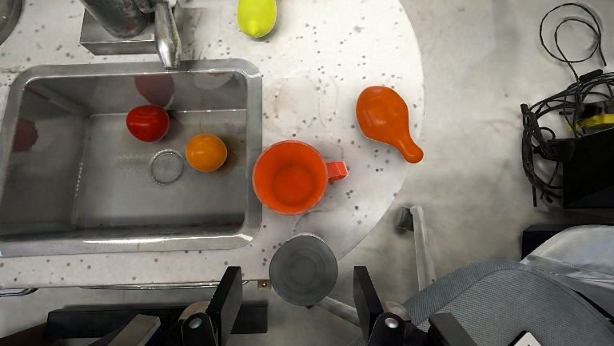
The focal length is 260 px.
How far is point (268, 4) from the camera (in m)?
0.235
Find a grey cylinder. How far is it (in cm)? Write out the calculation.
Position in the image: (294, 266)
Edges: (279, 295), (328, 246)
Size in the image = √((328 - 279)² + (295 - 246)²) = 69 px
Actual size ≈ 4.3 cm
Depth = focal length × actual size / size in the image = 260 × 4.3 / 69 = 16.2 cm
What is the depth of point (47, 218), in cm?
27.1
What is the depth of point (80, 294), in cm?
74.6
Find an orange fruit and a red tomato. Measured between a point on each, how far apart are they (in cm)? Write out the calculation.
Orange fruit: at (214, 150), depth ≈ 27.6 cm
Red tomato: at (142, 122), depth ≈ 27.8 cm
Difference in the image plane ≈ 8.5 cm
Depth difference = 27.8 - 27.6 = 0.2 cm
Distance = √(difference in the image plane² + depth difference²) = √(8.5² + 0.2²) = 8.5 cm
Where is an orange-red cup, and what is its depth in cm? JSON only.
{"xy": [293, 171], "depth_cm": 23.4}
